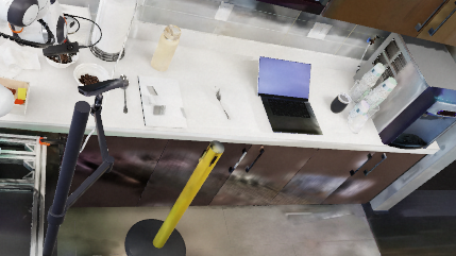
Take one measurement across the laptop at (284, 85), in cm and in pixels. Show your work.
True span ≈ 42.1 cm
Opposite edges: (280, 59), (293, 133)
Span in the image = √((293 - 280)² + (133 - 59)²) = 75 px
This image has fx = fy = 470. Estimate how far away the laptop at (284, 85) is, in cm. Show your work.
Distance = focal length × true span / span in the image = 470 × 42.1 / 75 = 263.8 cm
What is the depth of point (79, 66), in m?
2.075
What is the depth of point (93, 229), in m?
2.632
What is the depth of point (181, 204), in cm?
232.0
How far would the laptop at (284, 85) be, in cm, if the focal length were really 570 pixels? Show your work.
Distance = focal length × true span / span in the image = 570 × 42.1 / 75 = 320.0 cm
